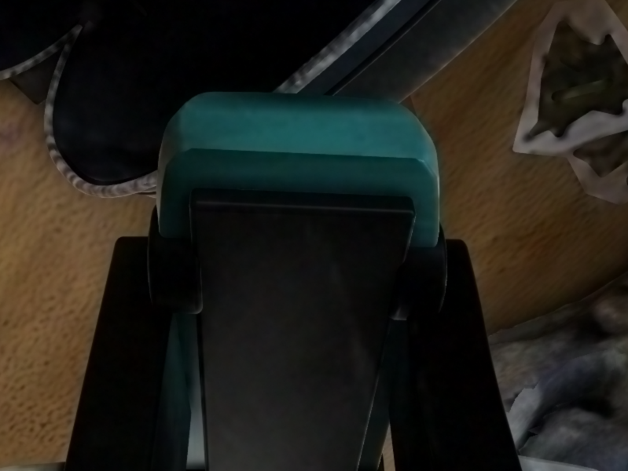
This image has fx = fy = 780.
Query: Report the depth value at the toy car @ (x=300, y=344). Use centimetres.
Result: 8.1
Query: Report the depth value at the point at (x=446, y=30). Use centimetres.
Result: 11.5
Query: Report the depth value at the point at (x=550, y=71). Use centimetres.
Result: 20.5
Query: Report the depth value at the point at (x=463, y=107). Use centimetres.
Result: 20.8
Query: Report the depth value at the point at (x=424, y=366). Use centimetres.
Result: 7.1
